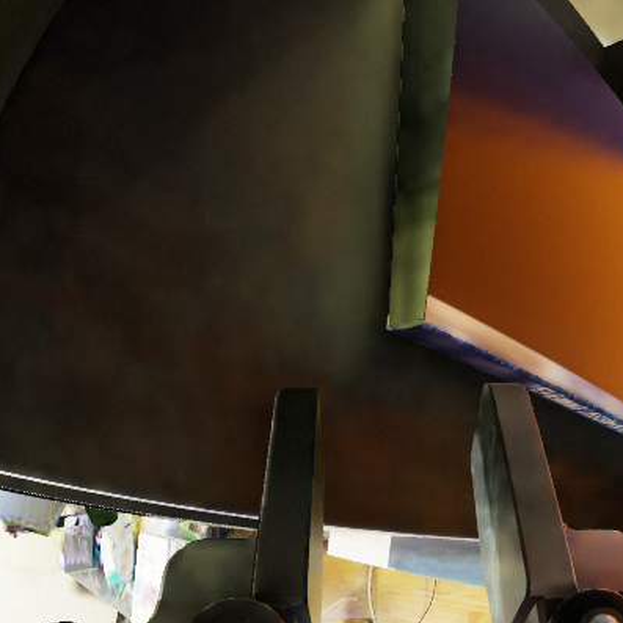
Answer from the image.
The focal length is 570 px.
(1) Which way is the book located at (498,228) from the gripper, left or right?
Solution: The answer is right.
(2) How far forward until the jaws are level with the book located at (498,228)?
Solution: 7.6 cm more.
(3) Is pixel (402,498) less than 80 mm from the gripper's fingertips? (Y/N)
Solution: Y
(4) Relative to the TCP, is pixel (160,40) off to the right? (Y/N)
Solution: N
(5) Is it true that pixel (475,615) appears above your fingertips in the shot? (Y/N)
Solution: N.
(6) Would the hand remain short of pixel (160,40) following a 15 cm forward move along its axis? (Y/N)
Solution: N
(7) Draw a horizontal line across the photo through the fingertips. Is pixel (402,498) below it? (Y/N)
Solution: Y.
